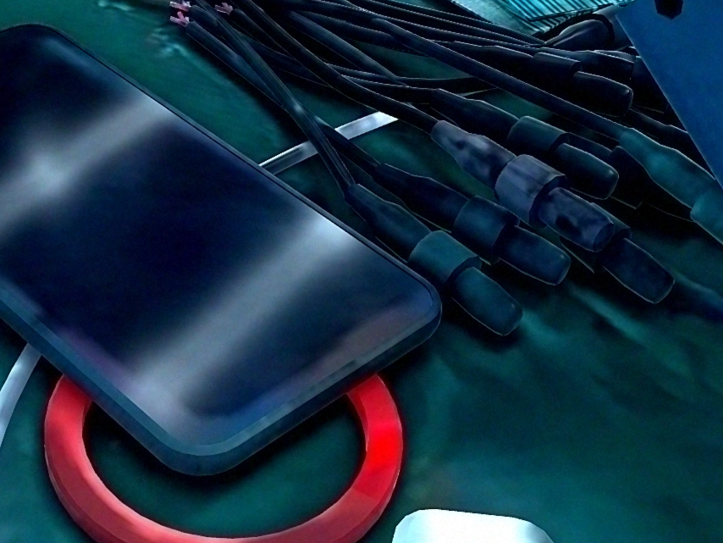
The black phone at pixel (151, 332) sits 10 in from the camera.
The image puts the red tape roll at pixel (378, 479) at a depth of 10 in.
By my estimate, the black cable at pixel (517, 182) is 11 in from the camera.
